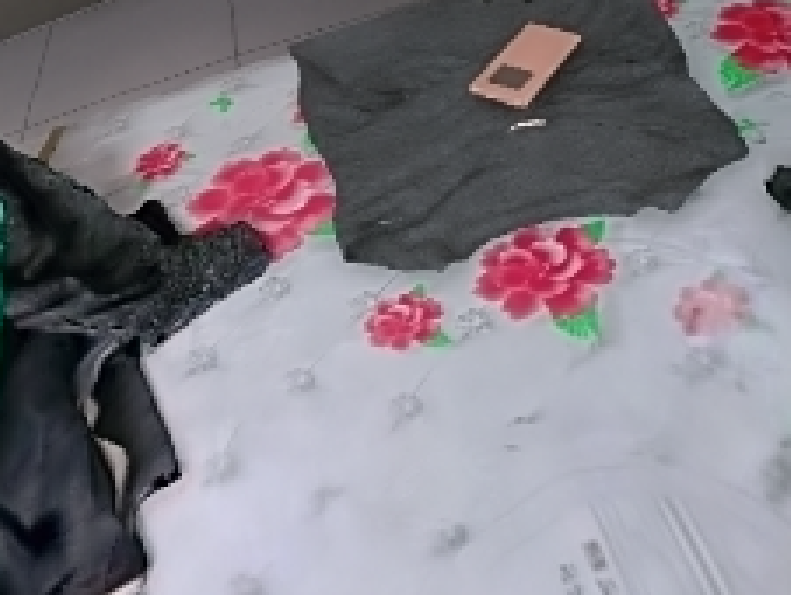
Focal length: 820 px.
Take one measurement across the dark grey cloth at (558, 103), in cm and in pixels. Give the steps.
True span ≈ 45.0 cm
Edges: (329, 170), (689, 65)
Apparent span = sqrt((689 - 329)^2 + (170 - 65)^2) = 375 px
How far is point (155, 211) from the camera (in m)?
0.934
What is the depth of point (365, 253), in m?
0.843
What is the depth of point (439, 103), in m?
0.985
